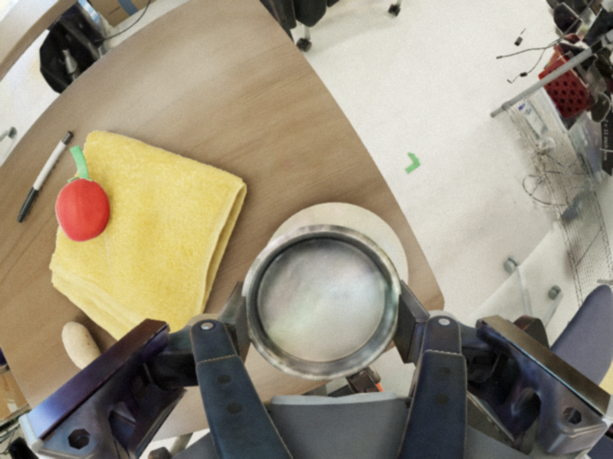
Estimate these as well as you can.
> Tell me the distance between the camera and the red tomato at column 83, row 211. Answer in a sentence.
Its depth is about 0.156 metres.
> Calculate the distance from the beige potato at column 84, row 346 to the surface at column 212, row 20. Tell me briefly.
Close to 0.372 metres.
> Find the real distance, not the image one, between the red tomato at column 83, row 211 and the surface at column 484, row 55. Answer in a sentence.
It comes to 1.622 metres.
> camera to the surface at column 280, row 176 distance pls
Tell me briefly.
Somewhere near 0.223 metres.
> Estimate the distance from the camera to the beige potato at column 84, row 346. Tell me briefly.
Roughly 0.190 metres.
> Please give distance of the surface at column 440, row 147 from the surface at column 280, row 176. Tell me briefly.
Best guess: 0.956 metres.
> The surface at column 440, row 147 or the surface at column 212, row 20: which one is nearer the camera? Answer in a sentence.
The closer one is the surface at column 212, row 20.
> camera to the surface at column 575, row 347 distance pls
Tell me briefly.
Depth: 0.456 metres.
